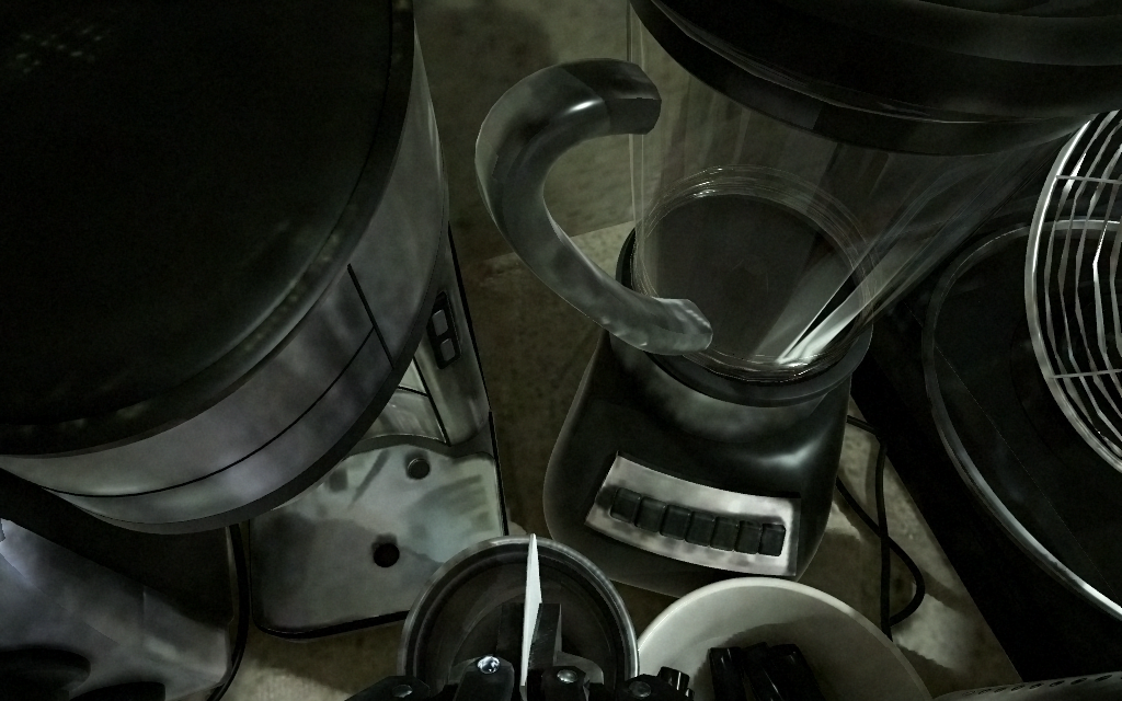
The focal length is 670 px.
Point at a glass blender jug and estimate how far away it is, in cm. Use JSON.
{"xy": [767, 227], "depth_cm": 20.8}
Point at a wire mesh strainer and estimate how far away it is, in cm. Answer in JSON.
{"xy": [1040, 344], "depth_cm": 20.3}
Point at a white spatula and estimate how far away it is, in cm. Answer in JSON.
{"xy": [529, 602], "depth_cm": 17.4}
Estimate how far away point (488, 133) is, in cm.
18.0
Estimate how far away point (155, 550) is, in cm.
31.7
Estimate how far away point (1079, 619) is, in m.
0.36
